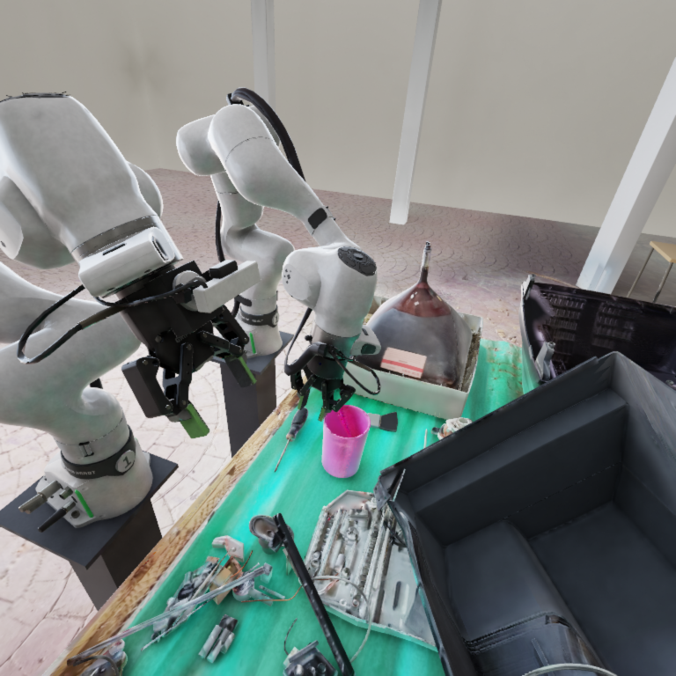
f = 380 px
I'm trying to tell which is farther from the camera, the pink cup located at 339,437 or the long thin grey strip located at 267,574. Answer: The pink cup.
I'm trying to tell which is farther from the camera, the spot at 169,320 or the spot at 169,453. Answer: The spot at 169,453.
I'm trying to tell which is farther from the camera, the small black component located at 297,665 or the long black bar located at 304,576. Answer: The long black bar.
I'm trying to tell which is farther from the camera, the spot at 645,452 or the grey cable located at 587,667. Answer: The spot at 645,452.
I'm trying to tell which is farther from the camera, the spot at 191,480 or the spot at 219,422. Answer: The spot at 219,422.
